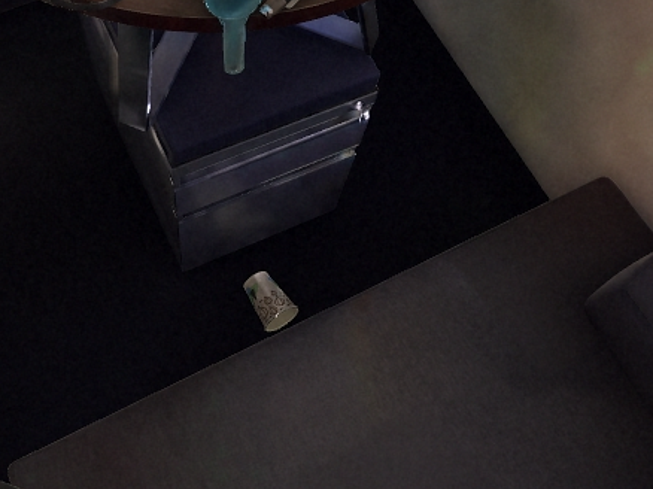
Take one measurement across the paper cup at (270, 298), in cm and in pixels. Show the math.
True span ≈ 13.5 cm
Opposite edges: (258, 272), (284, 325)
Span in pixels = √((284 − 258)² + (325 − 272)²) = 59 px
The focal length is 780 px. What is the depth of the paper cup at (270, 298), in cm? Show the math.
Distance = focal length × true span / span in pixels = 780 × 13.5 / 59 = 178.5 cm
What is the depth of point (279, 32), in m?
1.310
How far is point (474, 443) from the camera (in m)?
1.304
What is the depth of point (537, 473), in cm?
129.3
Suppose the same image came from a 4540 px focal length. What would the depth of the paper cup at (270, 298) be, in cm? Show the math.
Distance = focal length × true span / span in pixels = 4540 × 13.5 / 59 = 1038.8 cm
